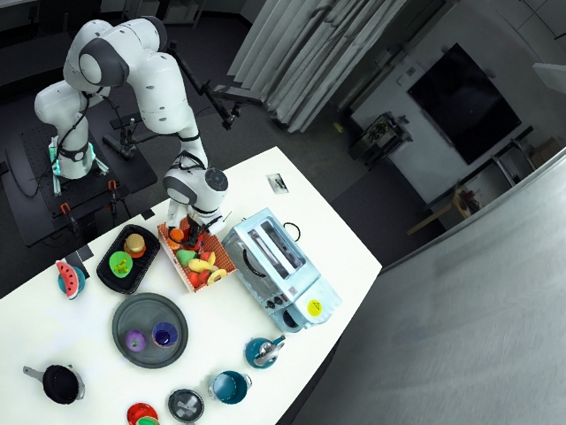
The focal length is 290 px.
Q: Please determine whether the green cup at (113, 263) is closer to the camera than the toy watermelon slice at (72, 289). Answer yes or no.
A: no
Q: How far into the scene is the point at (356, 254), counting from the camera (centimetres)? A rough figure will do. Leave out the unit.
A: 149
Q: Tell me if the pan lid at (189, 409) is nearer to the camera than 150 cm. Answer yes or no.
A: yes
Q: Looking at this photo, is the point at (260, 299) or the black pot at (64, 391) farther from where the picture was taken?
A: point at (260, 299)
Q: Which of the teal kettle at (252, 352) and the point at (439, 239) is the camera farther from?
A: point at (439, 239)
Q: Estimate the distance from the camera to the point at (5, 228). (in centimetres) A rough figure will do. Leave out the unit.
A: 121
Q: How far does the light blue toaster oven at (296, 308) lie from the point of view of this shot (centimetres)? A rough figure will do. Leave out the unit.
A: 91
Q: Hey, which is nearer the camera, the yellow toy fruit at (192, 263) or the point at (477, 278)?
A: yellow toy fruit at (192, 263)
